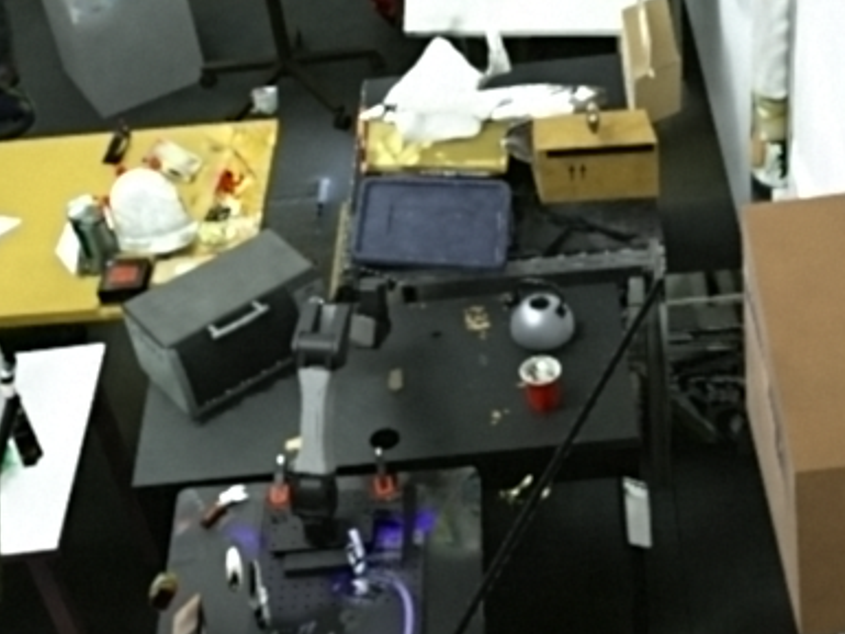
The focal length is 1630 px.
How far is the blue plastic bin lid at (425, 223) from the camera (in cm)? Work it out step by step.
Actual size ≈ 35.8 cm
Edges: (355, 220), (513, 227)
Size in pixels = √((513 − 355)² + (227 − 220)²) = 158 px
Distance = focal length × actual size / size in pixels = 1630 × 35.8 / 158 = 369.3 cm
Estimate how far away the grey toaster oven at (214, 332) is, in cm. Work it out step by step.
Actual size ≈ 43.8 cm
Edges: (144, 370), (322, 275)
Size in pixels = √((322 − 144)² + (370 − 275)²) = 202 px
Distance = focal length × actual size / size in pixels = 1630 × 43.8 / 202 = 353.4 cm
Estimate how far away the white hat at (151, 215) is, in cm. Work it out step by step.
Actual size ≈ 20.4 cm
Edges: (133, 171), (165, 249)
Size in pixels = √((165 − 133)² + (249 − 171)²) = 84 px
Distance = focal length × actual size / size in pixels = 1630 × 20.4 / 84 = 395.9 cm
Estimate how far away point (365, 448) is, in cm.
337.8
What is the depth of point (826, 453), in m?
2.715
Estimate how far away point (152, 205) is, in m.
3.840
